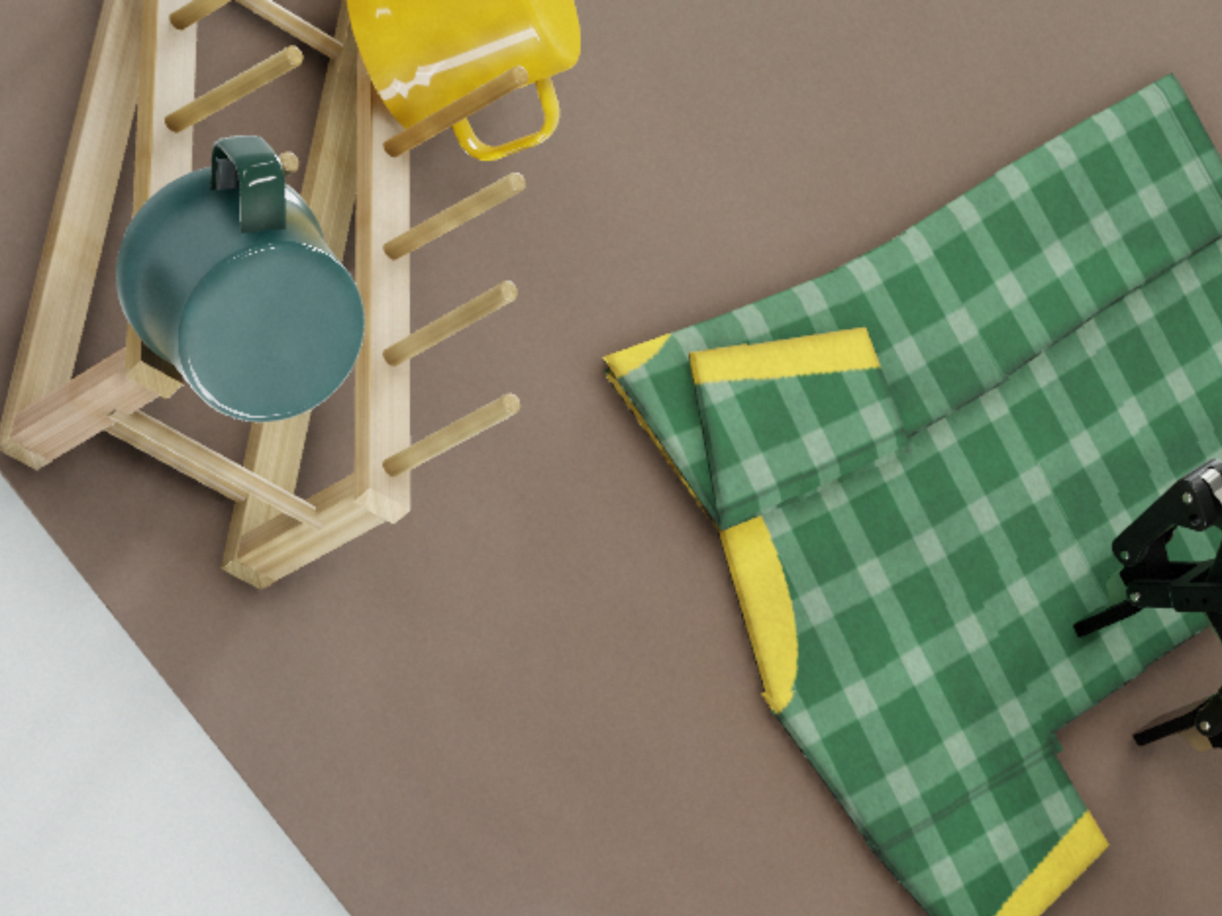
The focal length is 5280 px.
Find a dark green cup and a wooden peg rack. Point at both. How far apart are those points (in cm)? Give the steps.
Dark green cup: pixel (210, 240), depth ≈ 181.4 cm
Wooden peg rack: pixel (344, 155), depth ≈ 208.4 cm
Difference in the image plane ≈ 5.2 cm
Depth difference = 208.4 − 181.4 = 27.0 cm
Straight-line distance = √(difference in the image plane² + depth difference²) = √(5.2² + 27.0²) = 27.5 cm
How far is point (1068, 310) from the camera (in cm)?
235.0
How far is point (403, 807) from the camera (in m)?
2.00
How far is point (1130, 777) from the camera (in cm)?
228.8
